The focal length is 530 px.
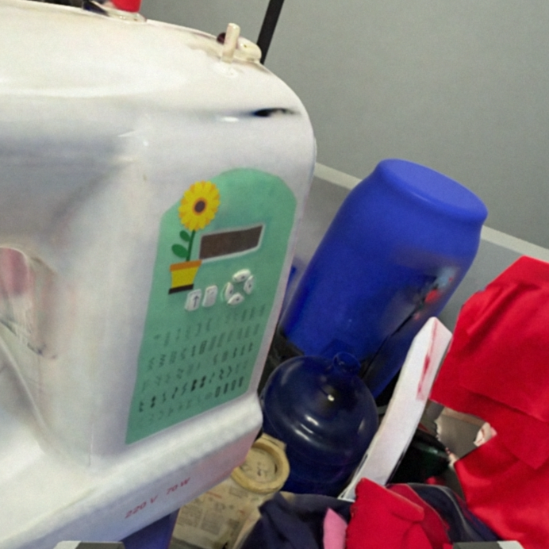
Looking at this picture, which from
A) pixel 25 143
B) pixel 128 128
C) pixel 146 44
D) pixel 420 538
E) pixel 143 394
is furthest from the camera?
pixel 420 538

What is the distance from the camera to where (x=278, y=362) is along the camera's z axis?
52.36 inches

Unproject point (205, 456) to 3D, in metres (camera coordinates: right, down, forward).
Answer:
(-0.047, 0.126, 0.369)

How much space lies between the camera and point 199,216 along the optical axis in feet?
0.891

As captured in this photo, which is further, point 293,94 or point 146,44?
point 293,94

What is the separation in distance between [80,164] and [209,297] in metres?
0.110

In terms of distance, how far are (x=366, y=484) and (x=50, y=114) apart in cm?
67.5

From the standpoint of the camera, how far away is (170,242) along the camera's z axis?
0.871 ft

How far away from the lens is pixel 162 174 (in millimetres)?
247

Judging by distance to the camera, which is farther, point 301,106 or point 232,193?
point 301,106

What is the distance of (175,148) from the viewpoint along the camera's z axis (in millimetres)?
251

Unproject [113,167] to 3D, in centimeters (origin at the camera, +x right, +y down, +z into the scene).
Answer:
(-7.0, -4.7, 23.4)

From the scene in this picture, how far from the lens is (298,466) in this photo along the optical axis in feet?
3.558

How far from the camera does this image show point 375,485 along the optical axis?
735 millimetres

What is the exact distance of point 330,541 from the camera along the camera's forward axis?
0.692m

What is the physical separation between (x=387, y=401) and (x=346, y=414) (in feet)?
1.383
